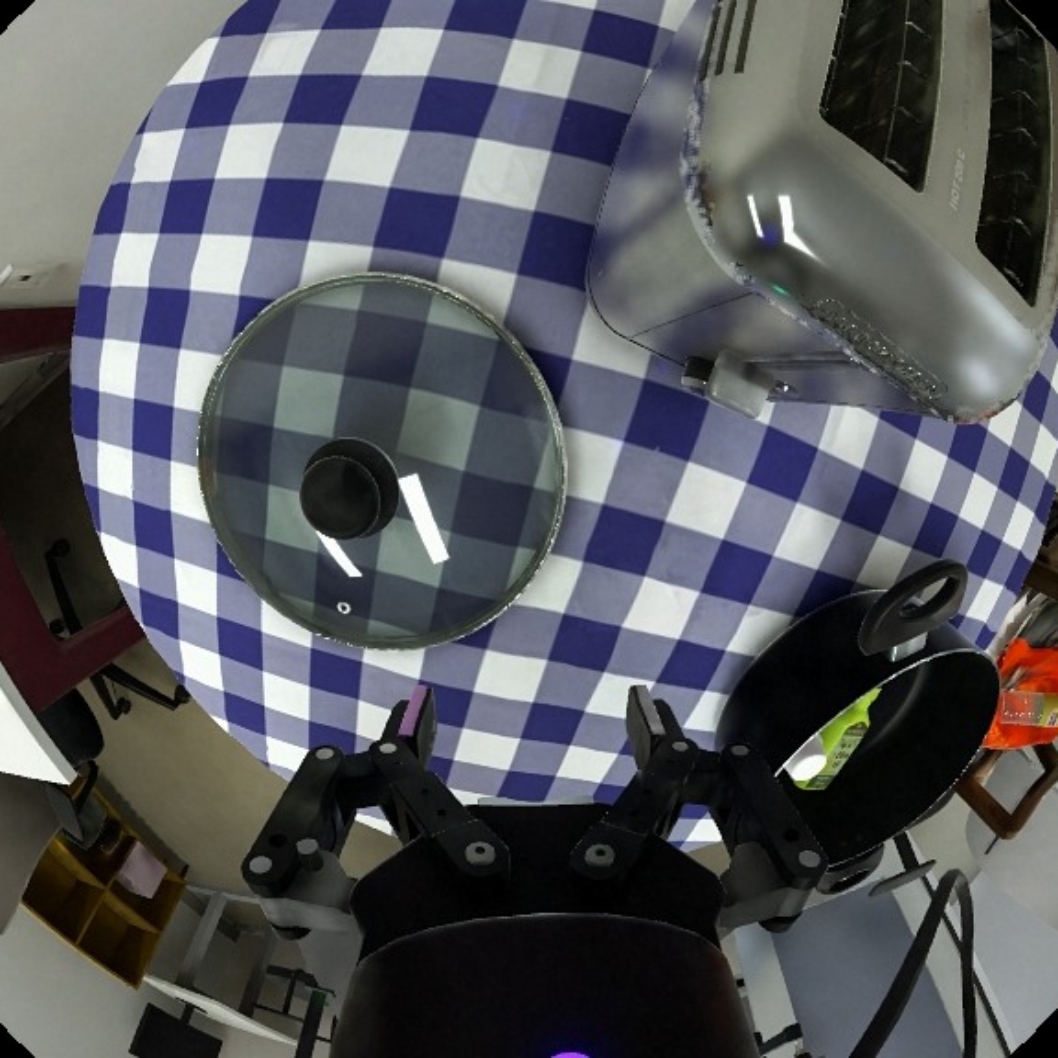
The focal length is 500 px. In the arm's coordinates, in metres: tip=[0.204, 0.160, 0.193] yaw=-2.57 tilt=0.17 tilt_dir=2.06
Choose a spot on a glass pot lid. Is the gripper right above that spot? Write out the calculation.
Glass pot lid: at (414, 449)
Spot straight below the gripper: (530, 566)
Offset right in the image ≈ -0.064 m
Offset up in the image ≈ 0.078 m
Image right, in the arm's axes = (cos(yaw), sin(yaw)) = (cos(-2.57), sin(-2.57)) = (-0.841, -0.541)
Image up, in the arm's axes = (-sin(yaw), cos(yaw)) = (0.541, -0.841)
Move = offset right × image right + offset up × image up = -0.064 × (-0.841, -0.541) + 0.078 × (0.541, -0.841) = (0.096, -0.031) m
New position = tip + move = (0.204, 0.160) + (0.096, -0.031) = (0.300, 0.129) m
Length of the move = √(0.096² + (-0.031)²) = 0.101 m
Lined up (within 0.02 m)? 0.101 ≥ 0.02, so no
